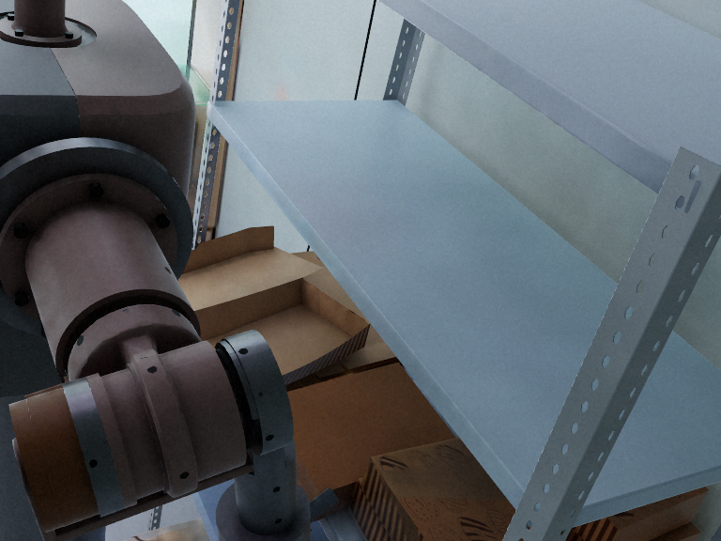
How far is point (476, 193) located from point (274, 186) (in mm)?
339

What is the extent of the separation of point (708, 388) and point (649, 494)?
0.232m

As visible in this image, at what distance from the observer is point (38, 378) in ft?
2.477

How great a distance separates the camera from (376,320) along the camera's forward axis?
1.049 metres

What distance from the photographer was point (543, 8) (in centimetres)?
99.2

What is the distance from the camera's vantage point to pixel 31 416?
0.449 metres

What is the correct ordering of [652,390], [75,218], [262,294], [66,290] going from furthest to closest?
[262,294] > [652,390] > [75,218] > [66,290]

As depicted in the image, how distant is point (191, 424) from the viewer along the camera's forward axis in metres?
0.463

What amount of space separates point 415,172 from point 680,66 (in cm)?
58.7

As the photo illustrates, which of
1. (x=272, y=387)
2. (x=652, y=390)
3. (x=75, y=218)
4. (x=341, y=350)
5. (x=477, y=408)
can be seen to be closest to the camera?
(x=272, y=387)

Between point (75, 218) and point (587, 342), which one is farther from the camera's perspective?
point (587, 342)

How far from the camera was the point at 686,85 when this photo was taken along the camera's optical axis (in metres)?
0.827

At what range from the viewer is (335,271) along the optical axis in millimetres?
1136

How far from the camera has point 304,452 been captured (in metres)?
1.223

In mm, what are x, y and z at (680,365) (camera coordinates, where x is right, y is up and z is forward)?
(407, -121, 1074)

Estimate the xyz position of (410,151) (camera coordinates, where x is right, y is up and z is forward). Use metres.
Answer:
(0.089, 0.210, 1.491)

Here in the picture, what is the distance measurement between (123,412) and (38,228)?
19.8cm

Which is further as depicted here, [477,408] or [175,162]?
[477,408]

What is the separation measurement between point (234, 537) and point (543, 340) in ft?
1.918

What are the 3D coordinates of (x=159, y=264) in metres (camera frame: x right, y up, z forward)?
(-0.135, 0.004, 0.565)

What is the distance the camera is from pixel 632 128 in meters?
0.683

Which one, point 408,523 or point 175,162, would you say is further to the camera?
point 408,523

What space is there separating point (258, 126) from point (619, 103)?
32.91 inches
